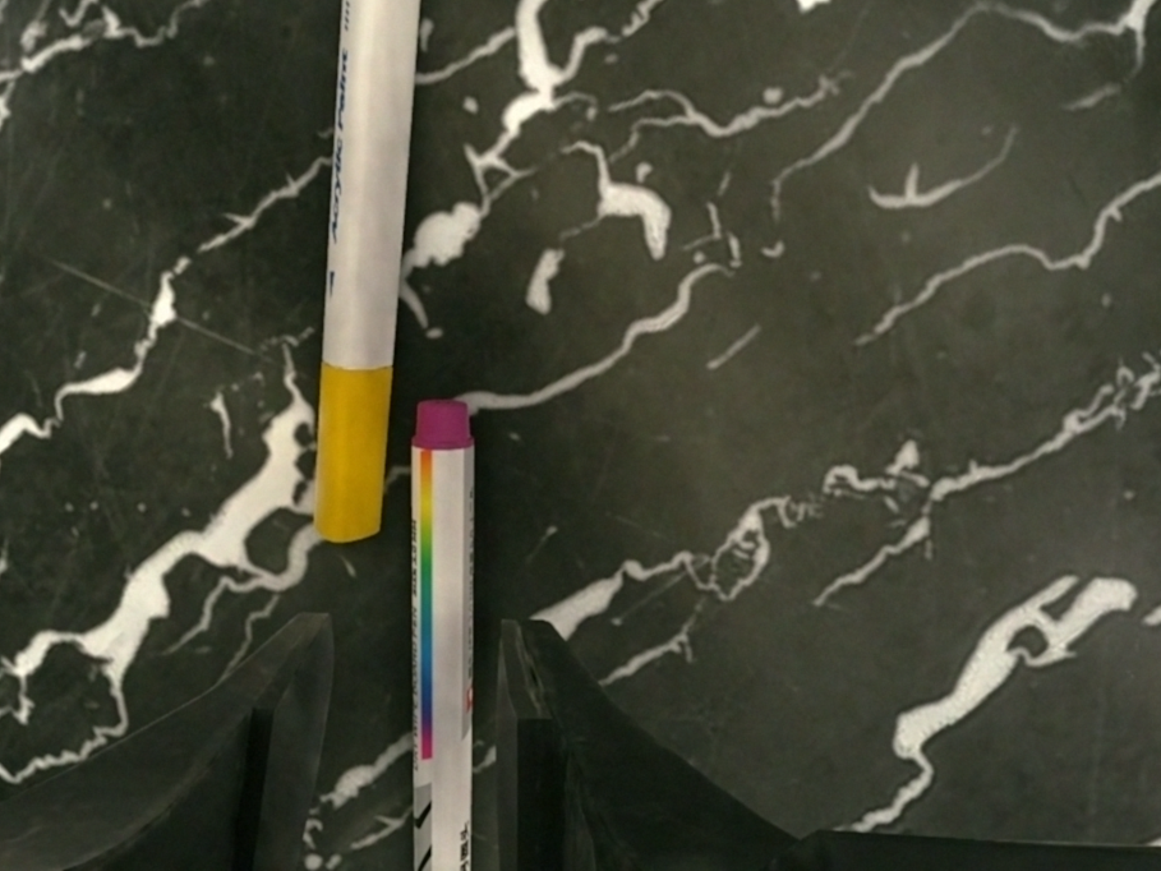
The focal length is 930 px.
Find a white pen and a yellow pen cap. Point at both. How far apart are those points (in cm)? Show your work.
White pen: at (450, 478), depth ~ 16.0 cm
Yellow pen cap: at (340, 474), depth ~ 15.9 cm
Gap in the image plane ~ 1.9 cm
Depth gap = 16.0 - 15.9 = 0.1 cm
Total distance = sqrt(gap in the image plane**2 + depth gap**2) = sqrt(1.9**2 + 0.1**2) = 1.9 cm
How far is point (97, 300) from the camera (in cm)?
16.8
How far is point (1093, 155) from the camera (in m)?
0.165
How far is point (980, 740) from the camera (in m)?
0.175
